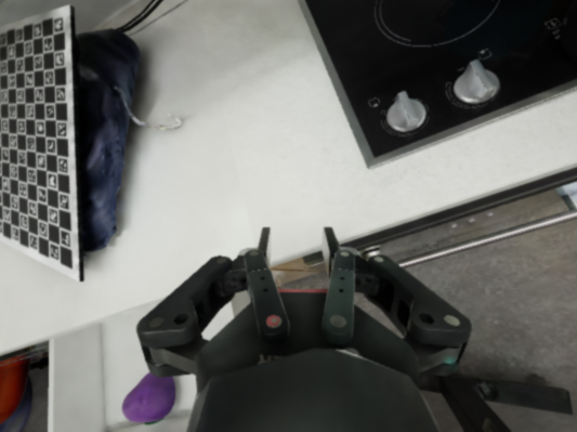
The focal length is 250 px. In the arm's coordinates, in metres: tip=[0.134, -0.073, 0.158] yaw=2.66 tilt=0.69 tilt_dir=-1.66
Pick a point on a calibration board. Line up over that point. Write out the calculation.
Calibration board: at (46, 210)
Spot straight below the gripper: (336, 256)
Gap right in the image ≈ -0.423 m
Gap up in the image ≈ 0.069 m
Image right, in the arm's axes = (cos(yaw), sin(yaw)) = (cos(2.66), sin(2.66)) = (-0.886, 0.463)
Image up, in the arm's axes = (-sin(yaw), cos(yaw)) = (-0.463, -0.886)
Move = gap right * image right + gap up * image up = -0.423 * (-0.886, 0.463) + 0.069 * (-0.463, -0.886) = (0.343, -0.257) m
Target = tip + move = (0.134, -0.073) + (0.343, -0.257) = (0.477, -0.330) m
Length of the move = sqrt(0.343^2 + (-0.257)^2) = 0.429 m
Lined up before moving (within 0.02 m)? 0.429 >= 0.02, so no
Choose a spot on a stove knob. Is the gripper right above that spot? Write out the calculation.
Stove knob: at (408, 109)
Spot straight below the gripper: (336, 256)
Gap right in the image ≈ 0.106 m
Gap up in the image ≈ 0.148 m
Image right, in the arm's axes = (cos(yaw), sin(yaw)) = (cos(2.66), sin(2.66)) = (-0.886, 0.463)
Image up, in the arm's axes = (-sin(yaw), cos(yaw)) = (-0.463, -0.886)
Move = gap right * image right + gap up * image up = 0.106 * (-0.886, 0.463) + 0.148 * (-0.463, -0.886) = (-0.162, -0.082) m
Target = tip + move = (0.134, -0.073) + (-0.162, -0.082) = (-0.028, -0.155) m
Length of the move = sqrt((-0.162)^2 + (-0.082)^2) = 0.182 m
Lined up (within 0.02 m)? 0.182 >= 0.02, so no
